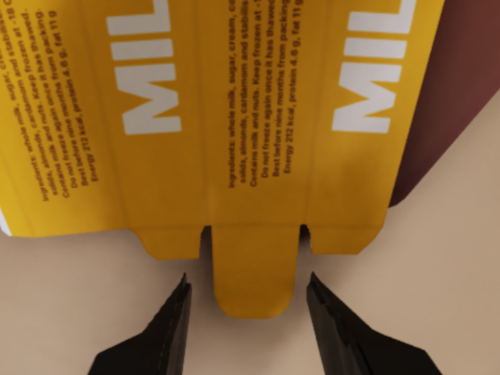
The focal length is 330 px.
Measured from the fingertips, the spot at pixel <484, 221> is 8.1cm away.
Measured from the fingertips, the spot at pixel <212, 370> is 5.2cm away.
